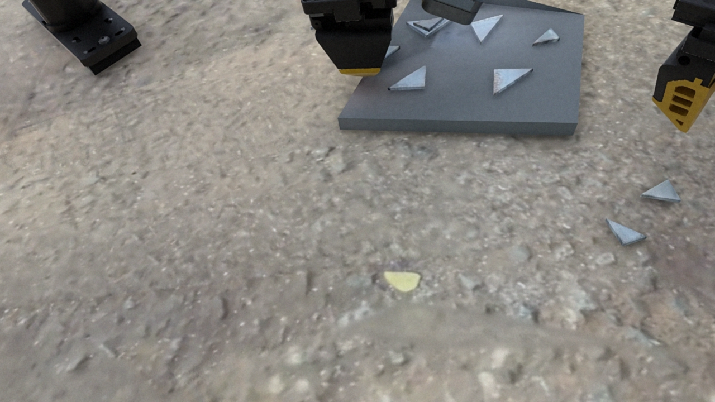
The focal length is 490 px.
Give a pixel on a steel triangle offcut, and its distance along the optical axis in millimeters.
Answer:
[659,192], 343 millimeters

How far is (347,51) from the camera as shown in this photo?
1.287 ft

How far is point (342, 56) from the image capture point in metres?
0.40

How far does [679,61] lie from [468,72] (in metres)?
0.19

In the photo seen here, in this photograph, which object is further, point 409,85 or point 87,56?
point 87,56

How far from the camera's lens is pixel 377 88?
1.439 feet

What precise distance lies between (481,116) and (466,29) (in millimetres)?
119

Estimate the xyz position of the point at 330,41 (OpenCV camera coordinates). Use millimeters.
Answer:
(-21, -125, 385)

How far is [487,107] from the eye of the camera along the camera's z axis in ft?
1.31

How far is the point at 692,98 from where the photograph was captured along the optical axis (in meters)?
0.28

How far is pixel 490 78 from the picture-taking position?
1.379ft

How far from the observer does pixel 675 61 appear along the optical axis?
266mm

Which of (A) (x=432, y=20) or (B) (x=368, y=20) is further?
(A) (x=432, y=20)

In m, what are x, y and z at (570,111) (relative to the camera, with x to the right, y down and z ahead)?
(0.165, -0.070, 0.381)

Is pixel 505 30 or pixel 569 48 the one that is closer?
pixel 569 48

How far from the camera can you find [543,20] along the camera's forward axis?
454 millimetres
